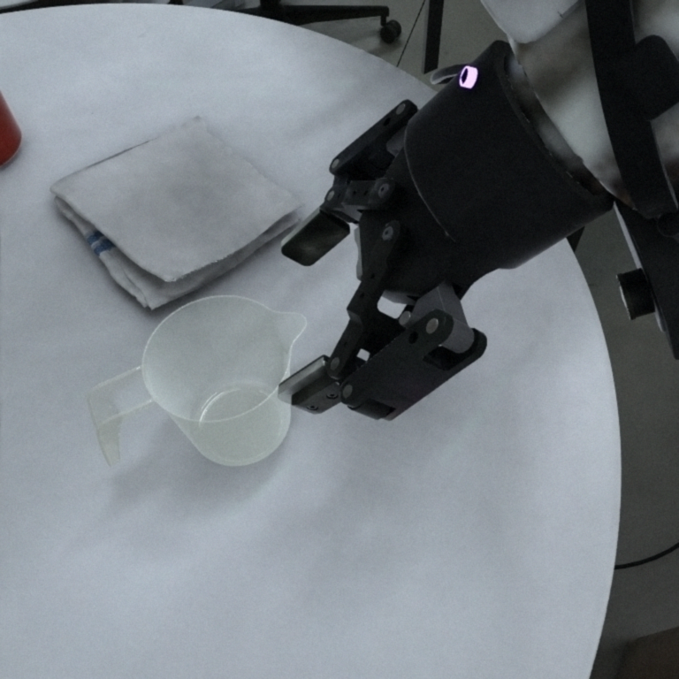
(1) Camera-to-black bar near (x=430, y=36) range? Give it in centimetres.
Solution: 60.6 cm
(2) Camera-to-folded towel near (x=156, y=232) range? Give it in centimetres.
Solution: 48.9 cm
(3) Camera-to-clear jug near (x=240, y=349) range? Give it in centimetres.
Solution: 41.3 cm
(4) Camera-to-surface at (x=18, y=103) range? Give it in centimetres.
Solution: 62.4 cm
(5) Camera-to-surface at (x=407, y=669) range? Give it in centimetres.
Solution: 34.0 cm
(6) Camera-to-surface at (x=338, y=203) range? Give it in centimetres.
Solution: 31.7 cm
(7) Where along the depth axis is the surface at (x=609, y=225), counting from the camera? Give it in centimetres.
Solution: 150.5 cm
